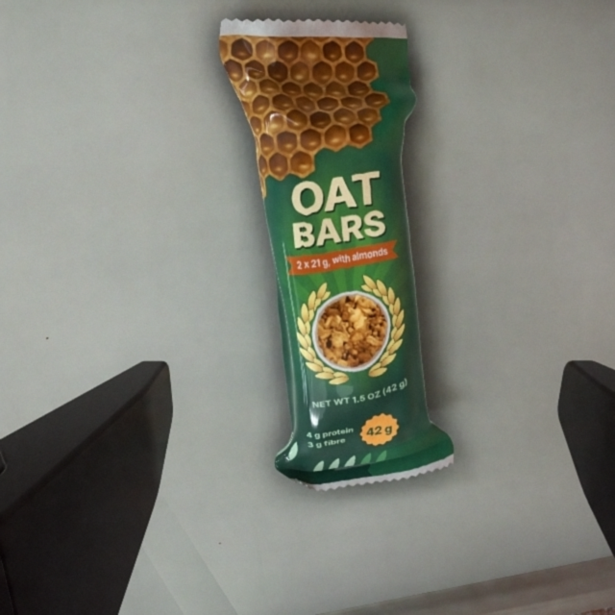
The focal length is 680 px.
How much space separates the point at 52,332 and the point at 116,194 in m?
0.047

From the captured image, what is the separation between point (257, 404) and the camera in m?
0.220

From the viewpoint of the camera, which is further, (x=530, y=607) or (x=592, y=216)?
(x=530, y=607)

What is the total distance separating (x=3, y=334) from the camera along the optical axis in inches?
8.11

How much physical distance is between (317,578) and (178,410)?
0.077 metres

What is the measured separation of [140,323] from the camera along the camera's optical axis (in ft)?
0.690

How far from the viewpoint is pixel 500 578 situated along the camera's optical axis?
242mm

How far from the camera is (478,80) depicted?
8.24 inches

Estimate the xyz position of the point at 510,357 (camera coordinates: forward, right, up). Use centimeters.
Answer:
(22.7, 6.8, -1.7)

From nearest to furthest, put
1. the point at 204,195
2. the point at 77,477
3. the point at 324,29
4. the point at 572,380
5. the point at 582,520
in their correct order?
1. the point at 77,477
2. the point at 572,380
3. the point at 324,29
4. the point at 204,195
5. the point at 582,520

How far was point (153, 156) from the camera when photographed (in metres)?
0.202

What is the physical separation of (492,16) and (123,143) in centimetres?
11.8

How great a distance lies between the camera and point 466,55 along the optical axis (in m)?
0.208

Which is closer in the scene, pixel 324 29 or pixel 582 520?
pixel 324 29

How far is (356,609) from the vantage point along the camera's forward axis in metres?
0.237

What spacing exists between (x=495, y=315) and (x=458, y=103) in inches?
2.72

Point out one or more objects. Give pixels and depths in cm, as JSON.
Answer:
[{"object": "green bar", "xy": [347, 113], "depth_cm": 18.6}]

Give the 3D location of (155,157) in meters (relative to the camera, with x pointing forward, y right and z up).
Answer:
(0.202, -0.045, 0.045)
